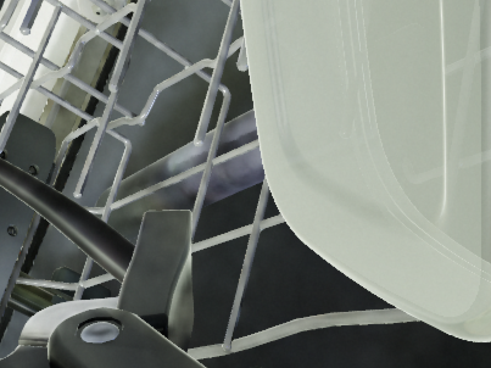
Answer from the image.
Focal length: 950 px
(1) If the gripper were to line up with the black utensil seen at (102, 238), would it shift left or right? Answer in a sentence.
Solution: With respect to the fingers, the black utensil seen at (102, 238) is located on the left.
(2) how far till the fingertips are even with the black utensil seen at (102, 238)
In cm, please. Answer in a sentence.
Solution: The approach depth from the fingertips to the black utensil seen at (102, 238) is about 27.5 cm.
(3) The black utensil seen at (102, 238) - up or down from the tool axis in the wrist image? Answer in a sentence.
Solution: In the wrist camera frame, the gripper points at the black utensil seen at (102, 238) by going down.
